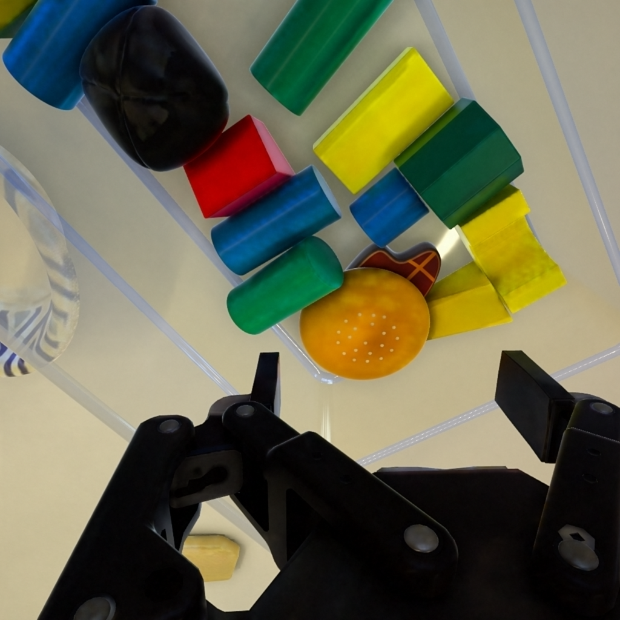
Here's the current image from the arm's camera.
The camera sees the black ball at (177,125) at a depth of 16cm.
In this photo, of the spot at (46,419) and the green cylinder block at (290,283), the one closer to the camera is the green cylinder block at (290,283).
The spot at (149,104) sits 16cm from the camera.
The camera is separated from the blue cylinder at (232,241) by 21cm.
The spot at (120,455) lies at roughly 34cm from the camera.
